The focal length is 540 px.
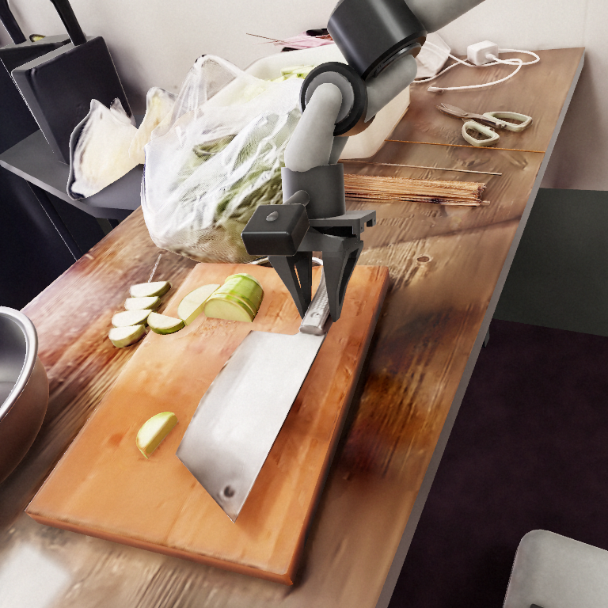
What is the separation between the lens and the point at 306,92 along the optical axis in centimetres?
44.6

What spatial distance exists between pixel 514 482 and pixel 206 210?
0.909 metres

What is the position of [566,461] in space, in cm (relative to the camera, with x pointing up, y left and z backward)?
(-34.1, -57.0, -117.9)

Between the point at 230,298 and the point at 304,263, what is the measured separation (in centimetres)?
10.0

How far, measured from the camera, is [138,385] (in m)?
0.563

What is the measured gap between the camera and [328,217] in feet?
1.570

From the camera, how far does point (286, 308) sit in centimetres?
60.0

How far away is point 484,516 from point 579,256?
637 mm

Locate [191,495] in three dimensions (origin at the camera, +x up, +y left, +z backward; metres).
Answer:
(-0.159, 0.093, -0.450)

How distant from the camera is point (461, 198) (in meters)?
0.708

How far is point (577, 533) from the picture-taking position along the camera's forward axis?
106.6 cm

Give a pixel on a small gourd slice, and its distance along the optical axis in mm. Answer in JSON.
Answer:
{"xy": [155, 322], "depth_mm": 622}

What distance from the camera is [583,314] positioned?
1.387 meters

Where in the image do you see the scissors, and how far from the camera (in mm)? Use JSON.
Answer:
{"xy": [497, 123], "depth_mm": 828}

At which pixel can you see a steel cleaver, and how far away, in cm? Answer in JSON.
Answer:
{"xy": [249, 409], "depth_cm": 46.1}

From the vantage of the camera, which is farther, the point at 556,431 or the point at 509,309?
the point at 509,309

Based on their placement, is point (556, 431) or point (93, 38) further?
point (93, 38)

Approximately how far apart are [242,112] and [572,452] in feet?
3.243

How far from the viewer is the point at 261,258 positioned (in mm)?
691

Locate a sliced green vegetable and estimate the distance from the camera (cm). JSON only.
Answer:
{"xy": [235, 310], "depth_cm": 59.2}

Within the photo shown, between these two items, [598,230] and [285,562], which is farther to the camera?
[598,230]
